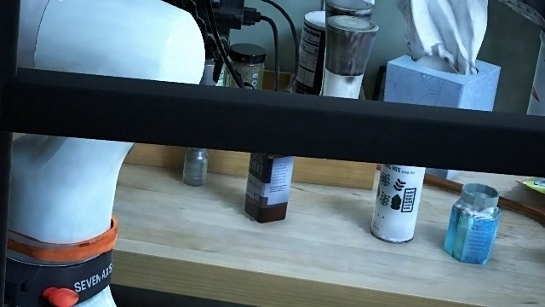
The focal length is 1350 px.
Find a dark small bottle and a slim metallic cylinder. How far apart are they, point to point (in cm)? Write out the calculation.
Dark small bottle: pixel (272, 180), depth ≈ 152.7 cm
Slim metallic cylinder: pixel (191, 178), depth ≈ 161.4 cm
Difference across the image ≈ 9.6 cm
Depth difference = 161.4 − 152.7 = 8.7 cm
Total distance = √(difference across the image² + depth difference²) = √(9.6² + 8.7²) = 13.0 cm
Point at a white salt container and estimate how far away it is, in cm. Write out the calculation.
Position in the image: (396, 226)
Opposite edges: (375, 199), (418, 207)
Size in the image = √((418 − 375)² + (207 − 199)²) = 44 px
Physical size ≈ 4.9 cm
Distance from the camera = focal length × physical size / size in the image = 1350 × 4.9 / 44 = 150.3 cm
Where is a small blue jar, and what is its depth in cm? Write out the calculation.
Position in the image: (472, 215)
Opposite edges: (466, 263), (481, 184)
Size in the image = √((481 − 466)² + (263 − 184)²) = 80 px
Physical size ≈ 9.2 cm
Distance from the camera = focal length × physical size / size in the image = 1350 × 9.2 / 80 = 155.2 cm
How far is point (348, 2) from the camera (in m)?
1.717
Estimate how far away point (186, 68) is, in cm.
113.9
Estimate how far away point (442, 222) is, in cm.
161.4
